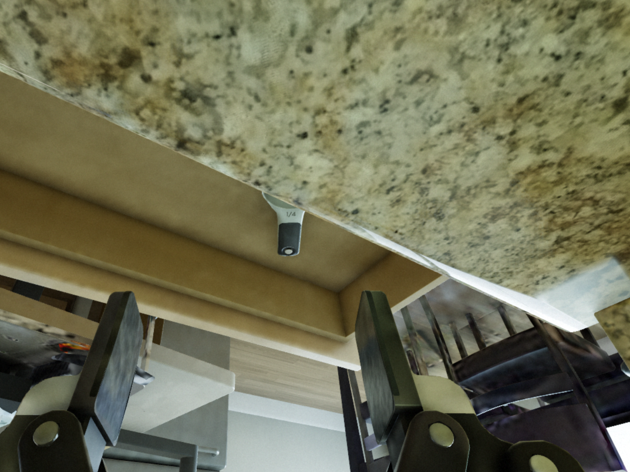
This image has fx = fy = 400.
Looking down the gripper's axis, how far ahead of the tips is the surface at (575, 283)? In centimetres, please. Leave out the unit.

13.0

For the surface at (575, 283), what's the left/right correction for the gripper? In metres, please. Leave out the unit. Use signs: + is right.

+0.250

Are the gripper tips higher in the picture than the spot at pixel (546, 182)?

no

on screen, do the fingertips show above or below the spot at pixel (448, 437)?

above

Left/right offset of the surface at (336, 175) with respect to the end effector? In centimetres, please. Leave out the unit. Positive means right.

+4.7

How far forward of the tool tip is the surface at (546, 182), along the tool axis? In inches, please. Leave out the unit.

4.5

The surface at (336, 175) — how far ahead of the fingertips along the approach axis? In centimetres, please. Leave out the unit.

11.1

